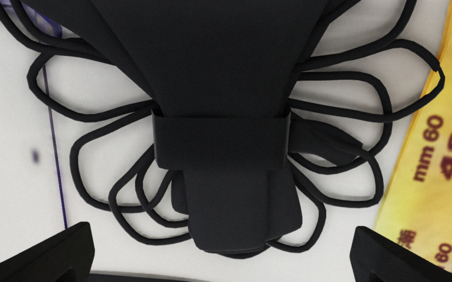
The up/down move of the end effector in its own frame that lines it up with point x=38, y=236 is 3.4 inches down.
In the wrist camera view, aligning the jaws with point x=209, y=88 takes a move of 0.3 inches left and 1.2 inches up.
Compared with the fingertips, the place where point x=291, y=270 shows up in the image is lower.
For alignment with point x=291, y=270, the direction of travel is right.
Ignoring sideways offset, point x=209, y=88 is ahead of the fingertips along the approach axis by 2.9 inches.
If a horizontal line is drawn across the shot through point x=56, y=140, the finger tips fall below it.
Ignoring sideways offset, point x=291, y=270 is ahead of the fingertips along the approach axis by 3.9 inches.
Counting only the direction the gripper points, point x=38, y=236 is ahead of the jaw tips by 3.9 inches.
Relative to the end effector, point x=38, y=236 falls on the left.
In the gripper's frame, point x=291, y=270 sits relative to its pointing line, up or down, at 4.8 inches down.
